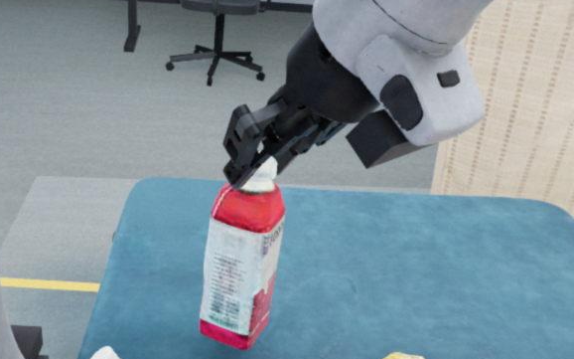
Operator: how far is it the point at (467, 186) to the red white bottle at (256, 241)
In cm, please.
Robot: 93.7 centimeters
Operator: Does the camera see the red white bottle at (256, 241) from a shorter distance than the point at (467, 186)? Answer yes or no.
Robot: yes
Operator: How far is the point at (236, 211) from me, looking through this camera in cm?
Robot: 51.5 centimeters
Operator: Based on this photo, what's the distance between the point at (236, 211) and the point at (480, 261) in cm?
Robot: 45.6 centimeters
